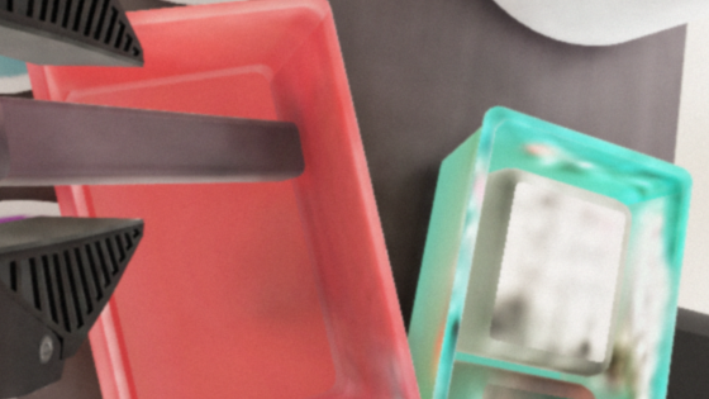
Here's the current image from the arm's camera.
**Question:** so is the spot at (491, 321) left of the tool tip or what
Options: Yes | No
**Answer:** No

**Question:** How distant is the spot at (377, 238) from the gripper fingertips?
Options: 55mm | 92mm
**Answer:** 92mm

**Question:** In image space from the wrist cam, does the gripper go up or down toward the spot at (491, 321)?
Options: up | down
**Answer:** down

**Question:** How far past the fingertips, in the pointing direction, is the spot at (491, 321)?
Options: 83mm | 180mm | 389mm | 38mm
**Answer:** 83mm

